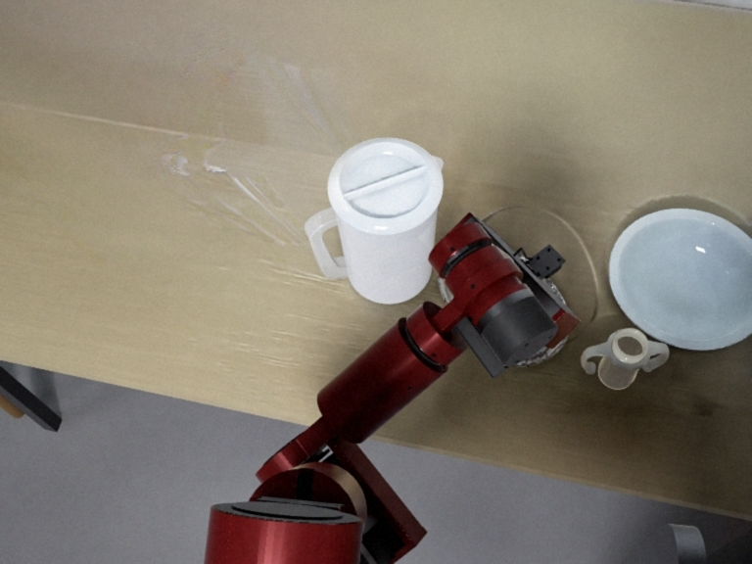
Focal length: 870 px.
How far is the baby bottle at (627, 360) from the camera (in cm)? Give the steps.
Real span ≈ 5.9 cm
Endpoints: (611, 335), (636, 374)
Span in the image = √((636 - 611)² + (374 - 335)²) = 46 px
Depth = focal length × real span / span in the image = 870 × 5.9 / 46 = 111.6 cm
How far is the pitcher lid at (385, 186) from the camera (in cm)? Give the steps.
Real span ≈ 13.4 cm
Endpoints: (328, 186), (443, 186)
Span in the image = 443 - 328 = 115 px
Depth = focal length × real span / span in the image = 870 × 13.4 / 115 = 101.4 cm
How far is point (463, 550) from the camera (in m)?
1.751
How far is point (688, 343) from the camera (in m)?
1.068
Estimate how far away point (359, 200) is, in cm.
101.2
